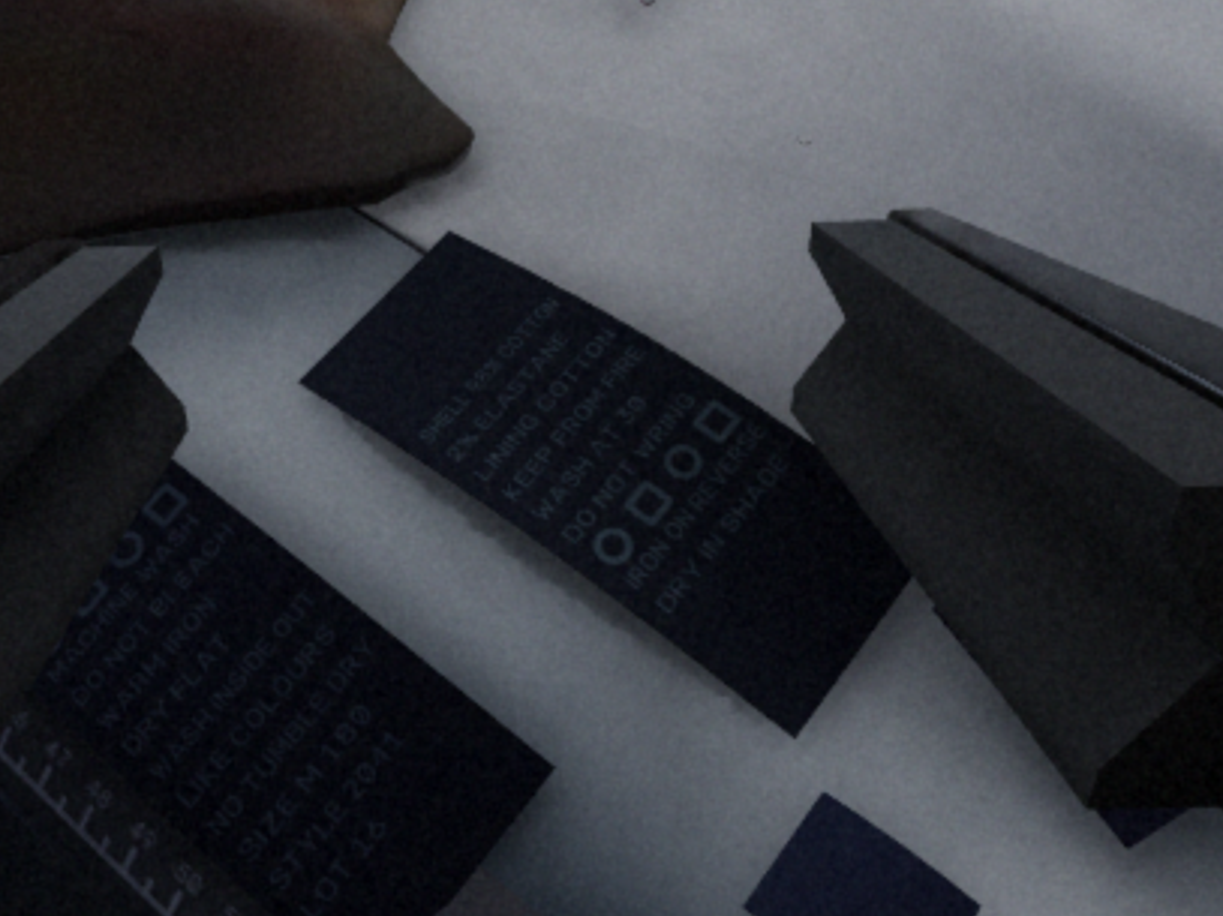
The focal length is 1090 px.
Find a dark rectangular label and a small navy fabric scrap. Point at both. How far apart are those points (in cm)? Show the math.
Dark rectangular label: at (205, 617), depth ≈ 16.2 cm
Small navy fabric scrap: at (899, 905), depth ≈ 14.4 cm
Gap in the image plane ≈ 10.2 cm
Depth gap = 16.2 − 14.4 = 1.8 cm
Distance = √(gap in the image plane² + depth gap²) = √(10.2² + 1.8²) = 10.4 cm
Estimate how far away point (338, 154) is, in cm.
19.6
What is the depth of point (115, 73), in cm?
20.0
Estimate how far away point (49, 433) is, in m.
0.089
